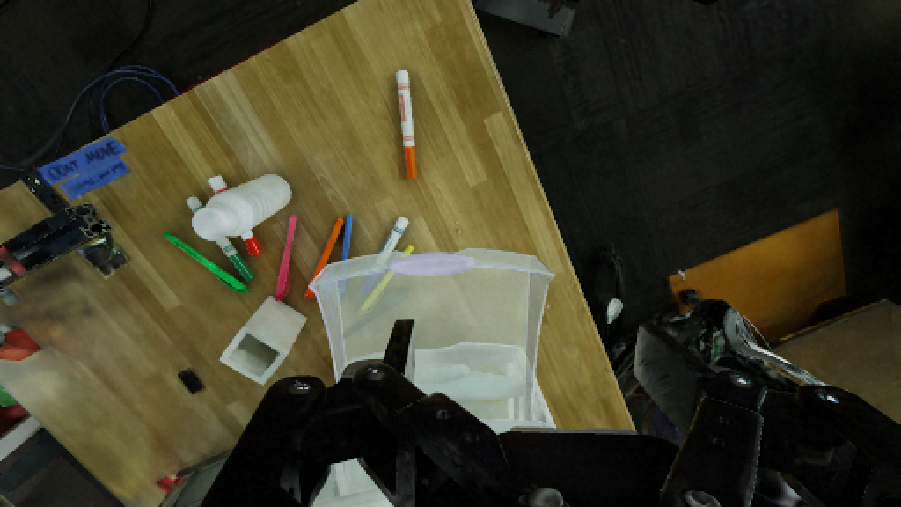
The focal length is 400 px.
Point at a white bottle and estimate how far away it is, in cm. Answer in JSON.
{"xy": [275, 191], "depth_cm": 51.1}
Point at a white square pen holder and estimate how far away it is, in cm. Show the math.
Location: (261, 347)
Edges: (242, 373), (287, 306)
Size in the image = √((287 - 242)² + (373 - 306)²) = 81 px
Real size ≈ 11.0 cm
Distance from the camera = focal length · real size / size in the image = 400 · 11.0 / 81 = 54.3 cm
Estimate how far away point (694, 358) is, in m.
0.13
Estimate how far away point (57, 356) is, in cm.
62.8
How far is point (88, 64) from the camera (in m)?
1.16
